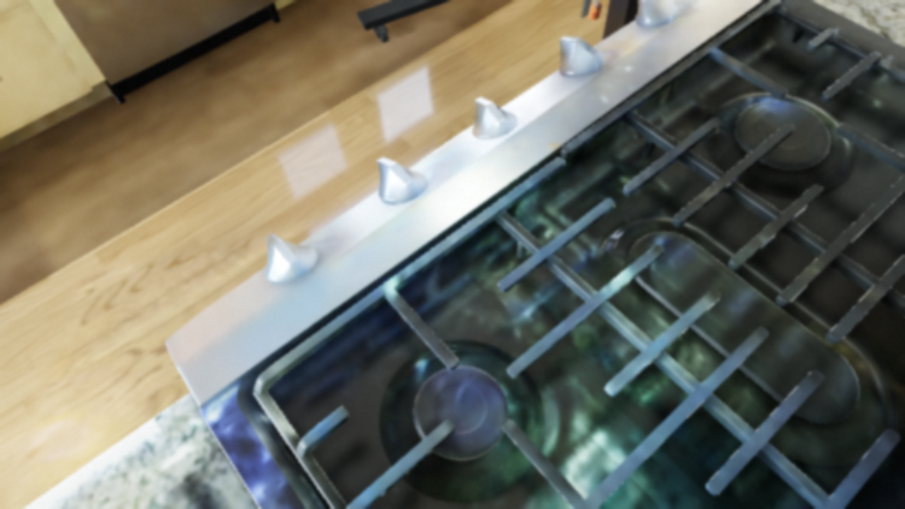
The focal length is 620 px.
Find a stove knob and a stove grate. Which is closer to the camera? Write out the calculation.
Stove knob: pixel (591, 60), depth ~ 64.6 cm
Stove grate: pixel (649, 354), depth ~ 46.2 cm
Depths: 46.2 < 64.6
Closer: stove grate
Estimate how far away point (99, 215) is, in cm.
174.3
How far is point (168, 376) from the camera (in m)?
1.471
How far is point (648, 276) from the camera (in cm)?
53.0
